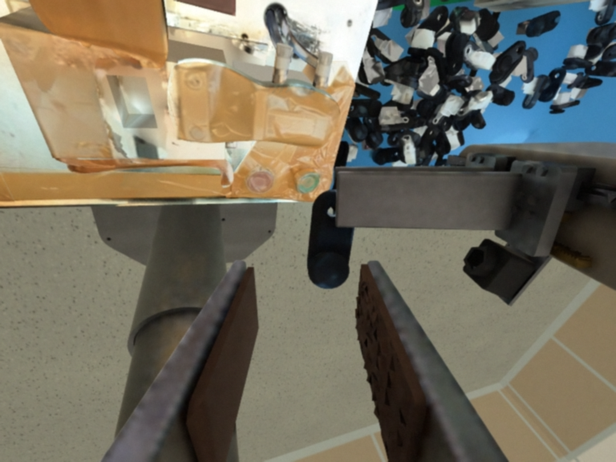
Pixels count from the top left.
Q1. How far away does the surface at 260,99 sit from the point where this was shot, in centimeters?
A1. Around 16.1 cm.

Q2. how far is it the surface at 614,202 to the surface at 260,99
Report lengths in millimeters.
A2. Straight line: 164 mm.

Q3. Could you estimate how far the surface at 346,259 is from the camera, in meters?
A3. I'd estimate 0.150 m.

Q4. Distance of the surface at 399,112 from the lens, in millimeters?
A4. Maybe 365 mm.

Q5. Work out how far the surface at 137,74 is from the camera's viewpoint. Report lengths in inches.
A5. That's 5.7 in.

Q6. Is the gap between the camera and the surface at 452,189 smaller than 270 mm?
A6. yes

